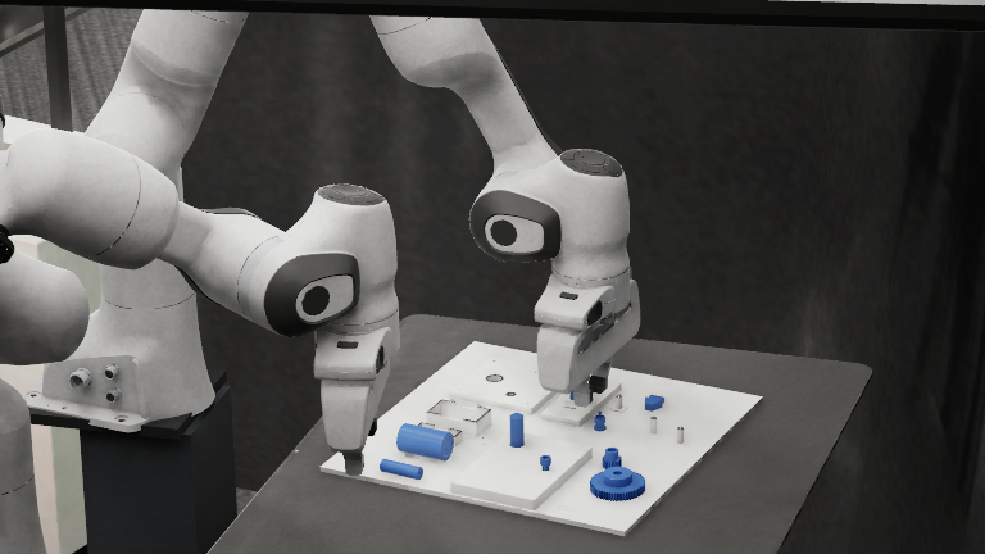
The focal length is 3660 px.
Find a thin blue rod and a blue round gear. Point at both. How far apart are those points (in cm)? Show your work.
Thin blue rod: at (405, 472), depth ~ 414.0 cm
Blue round gear: at (609, 480), depth ~ 409.2 cm
Gap in the image plane ~ 22.9 cm
Depth gap = 414.0 - 409.2 = 4.8 cm
Distance = sqrt(gap in the image plane**2 + depth gap**2) = sqrt(22.9**2 + 4.8**2) = 23.4 cm
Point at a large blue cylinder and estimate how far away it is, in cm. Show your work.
Pixel: (416, 443)
Edges: (397, 436), (452, 447)
Size in pixels = sqrt((452 - 397)**2 + (447 - 436)**2) = 56 px
Real size ~ 6.4 cm
Distance from the camera = focal length * real size / size in pixels = 3660 * 6.4 / 56 = 418.3 cm
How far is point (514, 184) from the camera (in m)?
4.123
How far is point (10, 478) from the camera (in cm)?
381.5
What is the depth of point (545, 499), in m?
4.087
